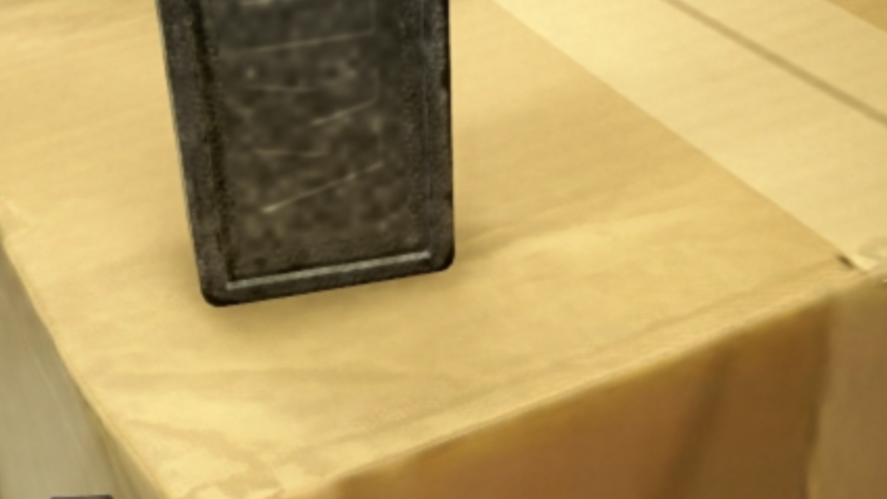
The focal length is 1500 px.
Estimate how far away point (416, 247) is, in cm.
29.0
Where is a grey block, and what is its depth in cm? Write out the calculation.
Pixel: (353, 109)
Edges: (165, 71), (450, 64)
Apparent span = √((450 − 165)² + (71 − 64)²) = 285 px
Real span ≈ 5.1 cm
Distance from the camera = focal length × real span ÷ apparent span = 1500 × 5.1 ÷ 285 = 26.8 cm
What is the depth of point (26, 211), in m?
0.330
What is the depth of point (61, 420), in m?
0.324
